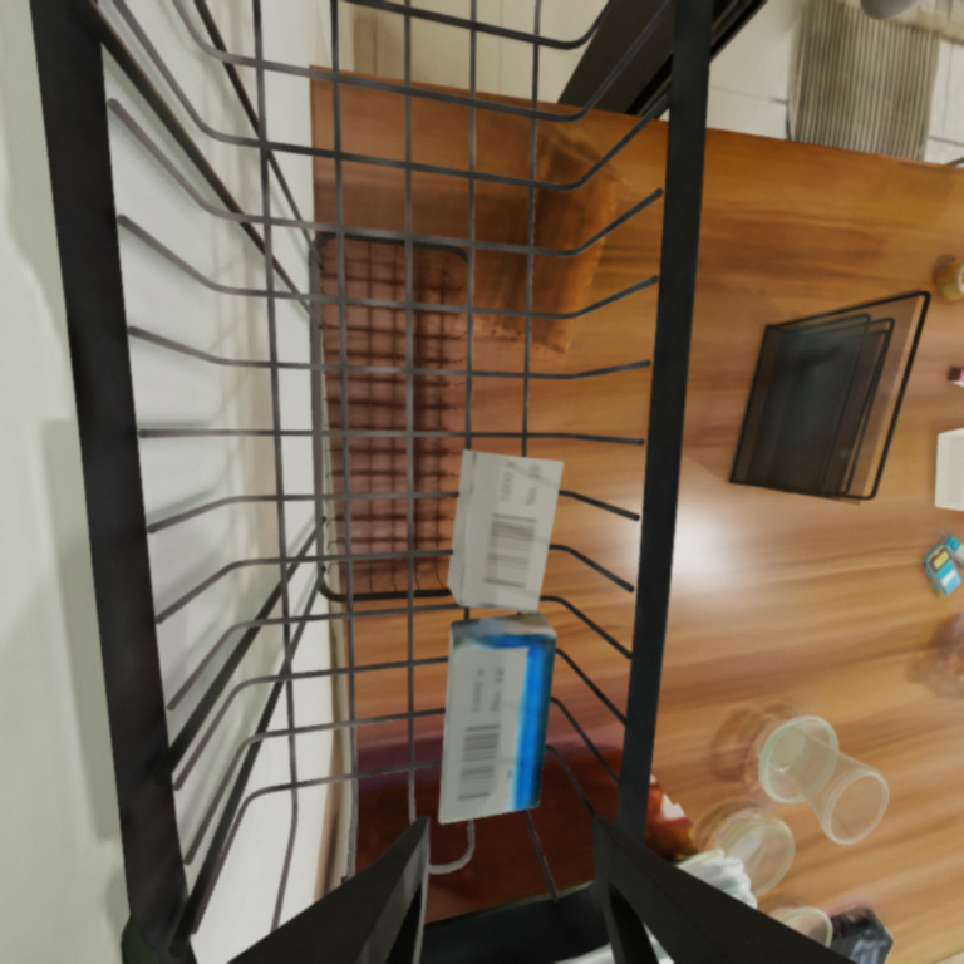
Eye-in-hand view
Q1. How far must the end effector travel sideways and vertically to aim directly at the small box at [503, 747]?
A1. I'd say 0.0 in left and 0.3 in up.

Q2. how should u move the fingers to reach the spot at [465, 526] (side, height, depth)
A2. Roughly 0.6 in left, 3.5 in up and 0.6 in forward.

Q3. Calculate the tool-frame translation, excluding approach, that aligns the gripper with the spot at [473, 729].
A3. The sideways and vertical offset from the gripper's axis to the spot at [473, 729] is 0.4 in left and 0.6 in up.

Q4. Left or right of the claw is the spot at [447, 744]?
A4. Going by the photo, left.

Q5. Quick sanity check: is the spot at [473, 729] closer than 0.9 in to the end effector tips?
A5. No.

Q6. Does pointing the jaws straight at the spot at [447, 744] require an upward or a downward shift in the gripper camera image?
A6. Head up to aim at the spot at [447, 744].

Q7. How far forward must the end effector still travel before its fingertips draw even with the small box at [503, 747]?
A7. I'd say 1.2 in.

